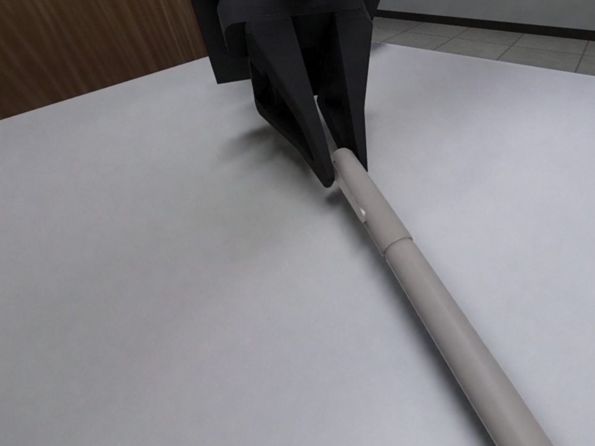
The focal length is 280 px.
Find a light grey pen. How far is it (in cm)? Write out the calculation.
Location: (491, 382)
Endpoints: (463, 391), (500, 366)
Size in the image = √((500 - 463)² + (391 - 366)²) = 45 px
Physical size ≈ 1.3 cm
Distance from the camera = focal length × physical size / size in the image = 280 × 1.3 / 45 = 8.1 cm
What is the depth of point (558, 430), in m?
0.087
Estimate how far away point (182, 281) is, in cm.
13.1
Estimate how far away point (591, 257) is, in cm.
13.3
